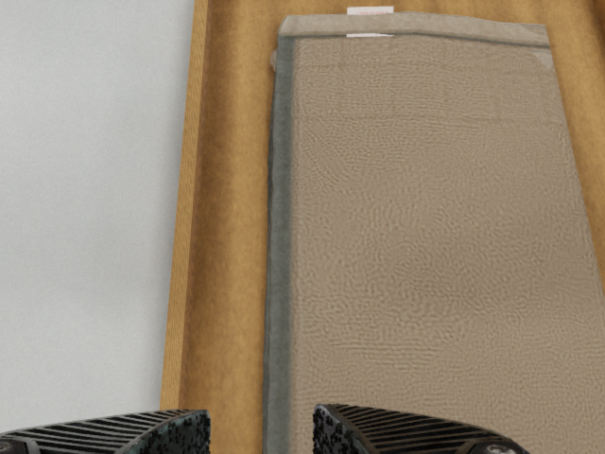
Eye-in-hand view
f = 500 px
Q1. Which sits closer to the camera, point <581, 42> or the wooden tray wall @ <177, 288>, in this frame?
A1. The wooden tray wall @ <177, 288>.

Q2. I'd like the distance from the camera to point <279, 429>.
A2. 8.7 inches.

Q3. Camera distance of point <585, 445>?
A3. 8.8 inches.

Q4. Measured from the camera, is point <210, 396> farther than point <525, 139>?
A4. No.

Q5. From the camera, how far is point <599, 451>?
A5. 8.8 inches.

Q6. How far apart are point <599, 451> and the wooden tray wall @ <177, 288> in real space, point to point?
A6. 8.0 inches.

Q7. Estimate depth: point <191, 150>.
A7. 10.2 inches.

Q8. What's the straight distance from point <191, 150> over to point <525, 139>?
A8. 7.2 inches.

